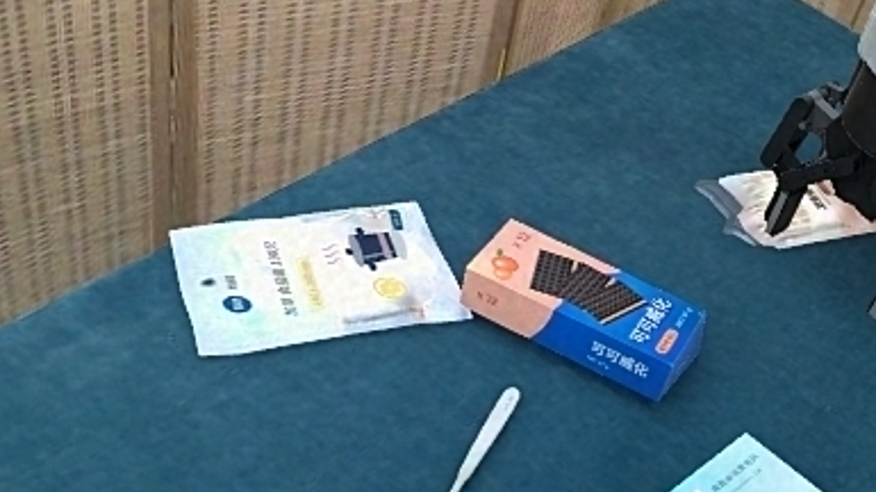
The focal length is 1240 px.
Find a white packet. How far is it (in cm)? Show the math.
Position in the image: (296, 272)
Opposite edges: (182, 295), (443, 256)
Apparent size = sqrt((443 - 182)^2 + (295 - 256)^2) = 264 px
Physical size ≈ 25.7 cm
Distance = focal length * physical size / apparent size = 1240 * 25.7 / 264 = 120.7 cm
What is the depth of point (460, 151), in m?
1.383
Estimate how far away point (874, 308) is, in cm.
82.0
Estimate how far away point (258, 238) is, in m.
1.201
